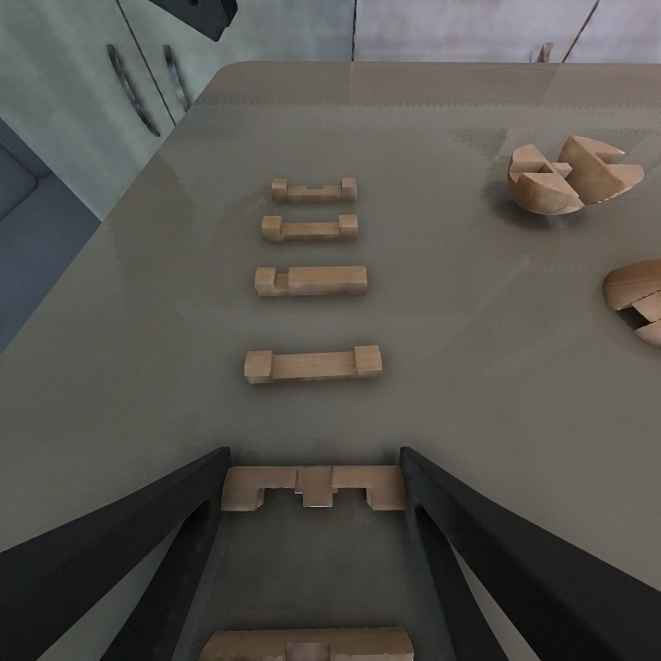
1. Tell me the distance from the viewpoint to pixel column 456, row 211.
16.0 cm.
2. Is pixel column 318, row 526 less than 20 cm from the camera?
Yes.
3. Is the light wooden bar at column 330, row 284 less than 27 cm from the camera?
Yes.
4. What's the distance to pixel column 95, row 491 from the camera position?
8.5 cm.
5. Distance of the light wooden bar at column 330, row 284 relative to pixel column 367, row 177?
11.6 cm.
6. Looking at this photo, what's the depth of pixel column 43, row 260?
84.1 cm.
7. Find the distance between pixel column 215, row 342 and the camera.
11.3 cm.
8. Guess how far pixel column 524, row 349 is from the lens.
11.1 cm.
